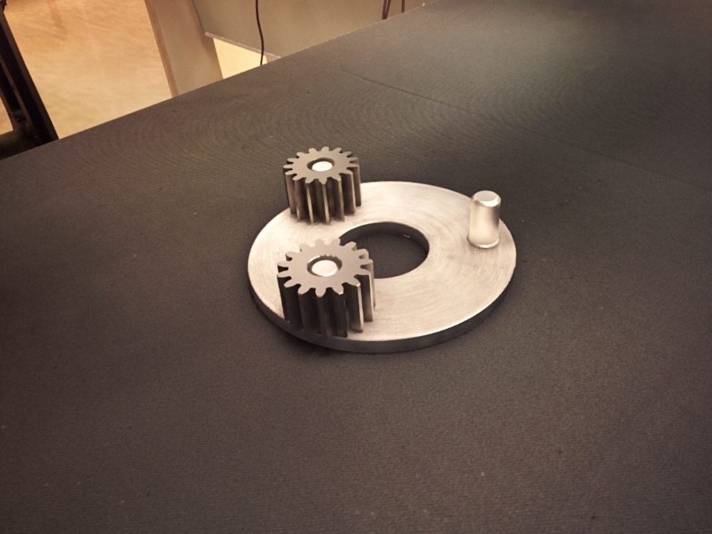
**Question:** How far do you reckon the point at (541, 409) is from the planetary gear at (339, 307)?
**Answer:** 3.6 inches

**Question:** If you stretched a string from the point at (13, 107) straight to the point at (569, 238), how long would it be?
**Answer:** 27.3 inches

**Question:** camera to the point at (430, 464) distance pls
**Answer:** 9.5 inches

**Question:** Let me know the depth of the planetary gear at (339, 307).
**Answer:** 10.8 inches

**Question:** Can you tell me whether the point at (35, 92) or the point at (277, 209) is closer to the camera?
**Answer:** The point at (277, 209)

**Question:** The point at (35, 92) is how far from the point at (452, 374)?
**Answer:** 25.5 inches

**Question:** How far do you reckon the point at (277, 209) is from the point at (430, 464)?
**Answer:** 7.8 inches

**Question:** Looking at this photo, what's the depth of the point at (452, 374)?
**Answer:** 10.9 inches

